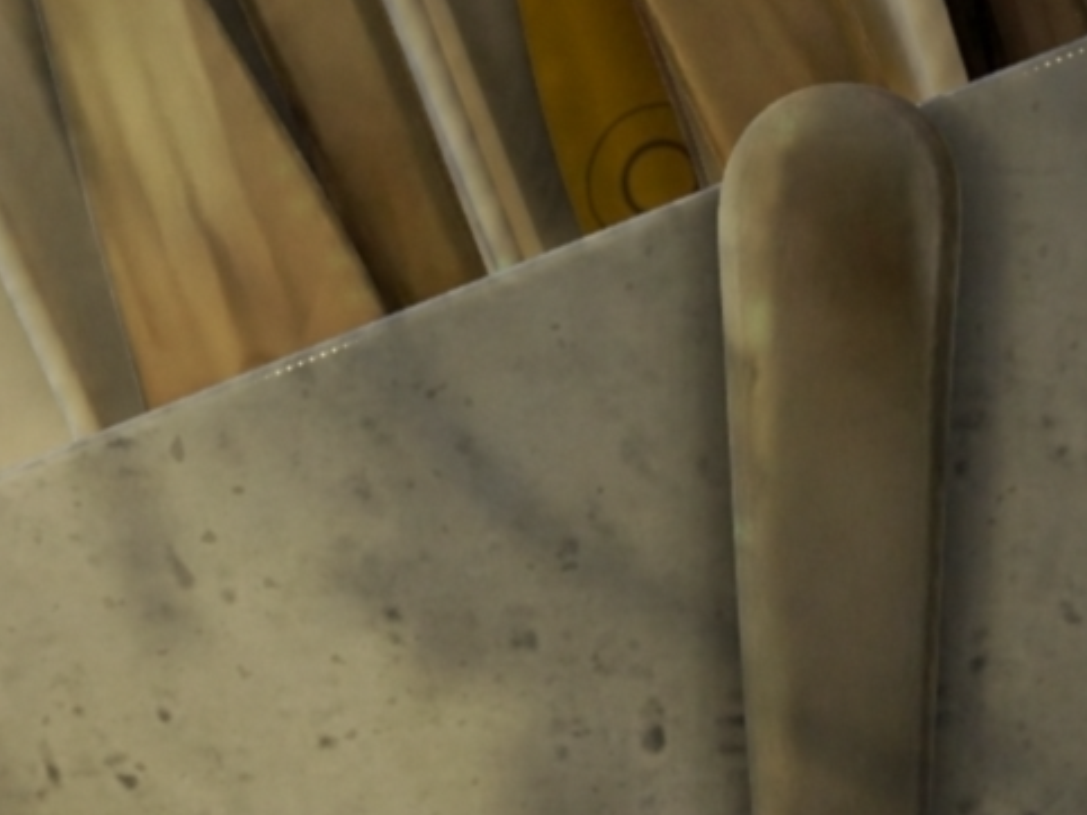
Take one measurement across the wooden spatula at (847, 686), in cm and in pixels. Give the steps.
Actual span ≈ 2.4 cm
Edges: (743, 686), (936, 686)
Span in pixels = 936 - 743 = 193 px
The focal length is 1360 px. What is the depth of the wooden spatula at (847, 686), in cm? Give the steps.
Distance = focal length · actual span / span in pixels = 1360 · 2.4 / 193 = 16.9 cm
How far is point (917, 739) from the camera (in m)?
0.17
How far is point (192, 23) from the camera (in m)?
0.27
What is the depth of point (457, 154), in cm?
26.7
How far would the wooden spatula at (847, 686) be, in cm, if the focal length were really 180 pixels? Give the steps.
Distance = focal length · actual span / span in pixels = 180 · 2.4 / 193 = 2.2 cm
